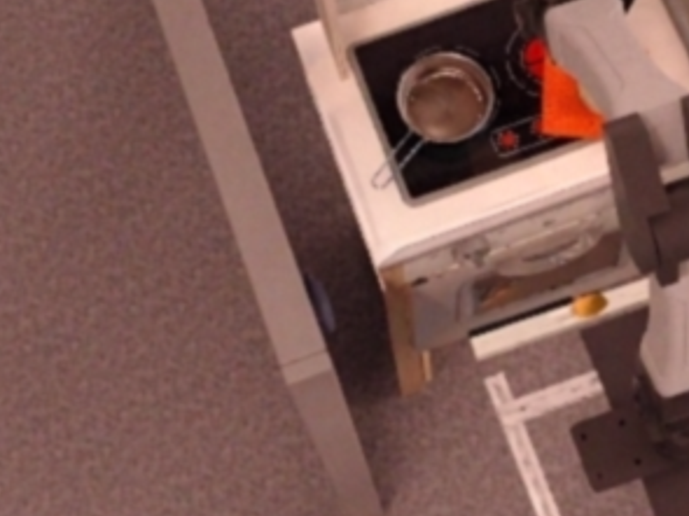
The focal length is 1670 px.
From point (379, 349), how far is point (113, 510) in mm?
426

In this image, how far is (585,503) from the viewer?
2241 mm

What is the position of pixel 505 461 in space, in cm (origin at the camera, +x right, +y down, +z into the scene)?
(21.8, 27.5, 226.6)

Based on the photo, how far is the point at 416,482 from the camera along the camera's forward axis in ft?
7.44

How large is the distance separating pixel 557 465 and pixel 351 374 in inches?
12.08

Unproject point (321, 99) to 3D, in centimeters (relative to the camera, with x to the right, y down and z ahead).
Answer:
(-2.5, -16.7, 175.1)

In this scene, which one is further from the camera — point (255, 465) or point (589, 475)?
point (255, 465)

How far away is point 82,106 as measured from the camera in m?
2.47

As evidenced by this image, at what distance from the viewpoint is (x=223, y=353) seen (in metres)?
2.34

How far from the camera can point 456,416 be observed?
2.29 m

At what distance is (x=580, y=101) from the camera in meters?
1.72

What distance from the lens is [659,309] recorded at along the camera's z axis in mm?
1386

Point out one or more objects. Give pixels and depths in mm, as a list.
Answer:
- silver pot (440,110): 1731 mm

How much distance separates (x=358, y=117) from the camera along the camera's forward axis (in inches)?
68.56

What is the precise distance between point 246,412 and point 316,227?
0.929 feet

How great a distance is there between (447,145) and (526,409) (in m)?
0.28
